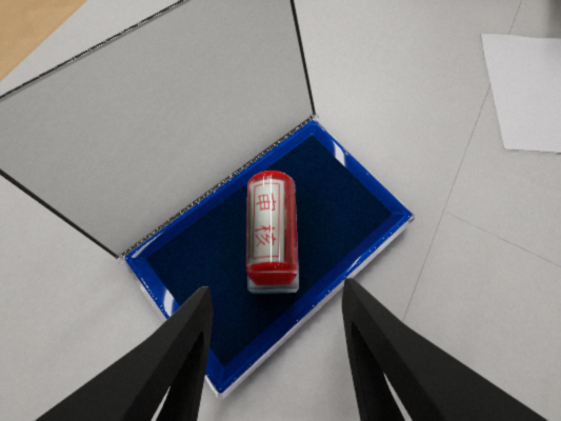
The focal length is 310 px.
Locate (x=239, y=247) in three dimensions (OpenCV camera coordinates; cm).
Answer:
(-2.1, 2.0, 16.5)

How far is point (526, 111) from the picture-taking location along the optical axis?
0.213 metres

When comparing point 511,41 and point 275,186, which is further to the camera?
point 511,41

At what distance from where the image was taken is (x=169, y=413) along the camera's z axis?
0.293 ft

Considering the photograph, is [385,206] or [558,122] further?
[558,122]

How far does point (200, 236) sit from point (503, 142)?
20.4 cm

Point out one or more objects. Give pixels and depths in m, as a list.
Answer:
- red stamp (272, 186): 0.117 m

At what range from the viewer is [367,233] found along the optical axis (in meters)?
0.168

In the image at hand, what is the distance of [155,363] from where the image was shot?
0.222 feet

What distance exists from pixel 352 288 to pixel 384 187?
0.307ft

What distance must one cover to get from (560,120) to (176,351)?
275mm

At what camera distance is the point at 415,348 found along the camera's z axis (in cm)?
6.7

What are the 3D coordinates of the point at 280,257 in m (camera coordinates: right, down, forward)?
(0.000, 0.016, 0.109)

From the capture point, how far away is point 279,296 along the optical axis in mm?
157

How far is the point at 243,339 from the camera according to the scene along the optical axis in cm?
15.0

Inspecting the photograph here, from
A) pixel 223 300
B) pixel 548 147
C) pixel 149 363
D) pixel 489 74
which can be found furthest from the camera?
pixel 489 74

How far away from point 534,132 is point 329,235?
0.165 metres

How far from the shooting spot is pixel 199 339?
10.2cm
